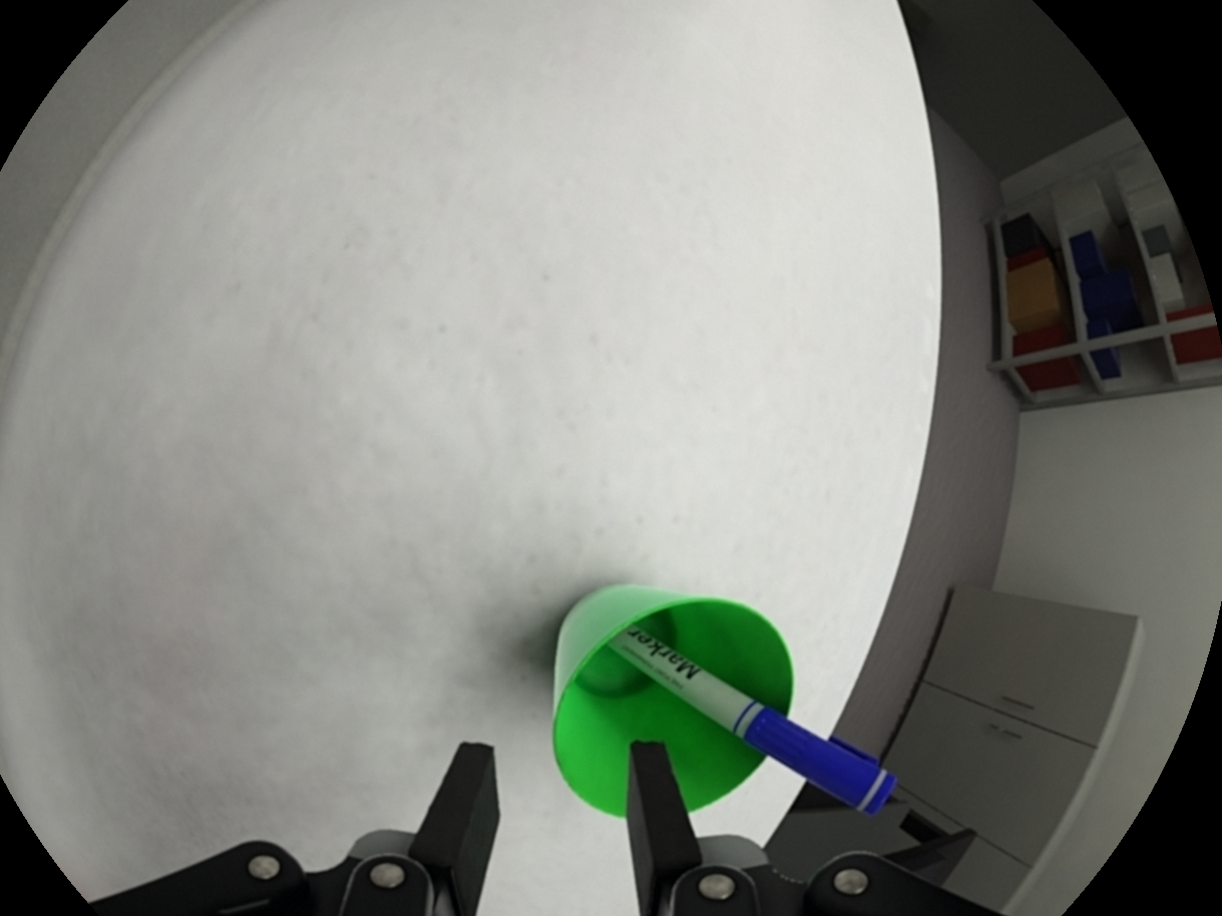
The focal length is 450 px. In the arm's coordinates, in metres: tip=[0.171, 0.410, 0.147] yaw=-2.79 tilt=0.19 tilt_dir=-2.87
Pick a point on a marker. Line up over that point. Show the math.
Marker: at (677, 672)
Spot straight below the gripper: (527, 644)
Offset right in the picture ≈ 0.048 m
Offset up in the picture ≈ 0.005 m (as if seen from straight overhead; perspective puts the point's pixel below the landing spot)
Picture right, in the arm's axes = (cos(yaw), sin(yaw)) = (cos(-2.79), sin(-2.79)) = (-0.939, -0.344)
Picture up, in the arm's axes = (-sin(yaw), cos(yaw)) = (0.344, -0.939)
Move = offset right × picture right + offset up × picture up = 0.048 × (-0.939, -0.344) + 0.005 × (0.344, -0.939) = (-0.043, -0.021) m
Target = tip + move = (0.171, 0.410) + (-0.043, -0.021) = (0.128, 0.389) m
Length of the move = √((-0.043)² + (-0.021)²) = 0.048 m
Lined up before the move (within 0.02 m)? 0.048 ≥ 0.02, so no
